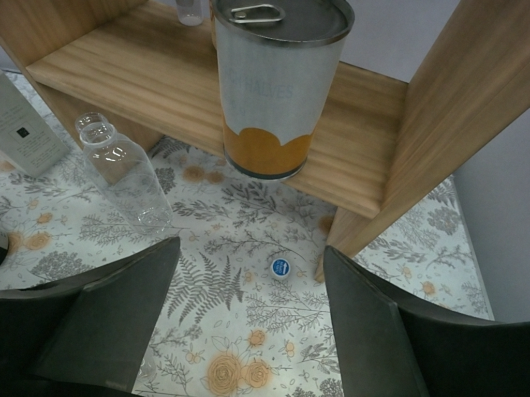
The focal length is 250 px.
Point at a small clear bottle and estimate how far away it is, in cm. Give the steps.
Pixel: (102, 158)
Endpoints: (99, 192), (146, 155)
Size in the image = sqrt((146 - 99)^2 + (192 - 155)^2) = 60 px
True size ≈ 6.5 cm
Depth = focal length * true size / size in the image = 250 * 6.5 / 60 = 27.1 cm
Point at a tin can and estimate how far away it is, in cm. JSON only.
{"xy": [285, 70], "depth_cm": 12.4}
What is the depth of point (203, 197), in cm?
44.1
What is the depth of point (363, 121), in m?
0.256
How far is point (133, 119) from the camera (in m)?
0.245
